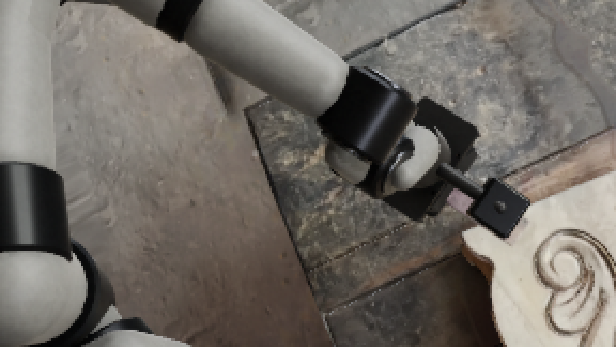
### How far from the camera would you say point (465, 127) is, in centimeters? A rough figure will do. Spell it out.
One hundred four centimetres.

### Point (396, 116) and point (465, 127): distance, in centimeters? A rough figure will do. Spell it out.
Eighteen centimetres.

### what's the real distance point (593, 108) to point (43, 121)
Use centimeters. A rough figure will do. Spell it out.
Sixty-two centimetres.

### Which would the camera see as farther away: point (593, 108) or point (396, 116)?
Point (593, 108).

### Along the viewing direction, how far away is point (43, 121), in centimeters? A rough figure will do. Spell it out.
Eighty-one centimetres.

### I'd like the distance from the camera to point (353, 73). Use centimeters. A rough figure will do. Spell it out.
Eighty-eight centimetres.

### What's the distance from my viewpoint to point (131, 343), in centimeters? A rough figure will do. Spell it out.
Eighty-three centimetres.

### Can you tell how far point (253, 65) is from the camera, in centimeters? A rough figure will do. Spell it out.
Eighty-eight centimetres.

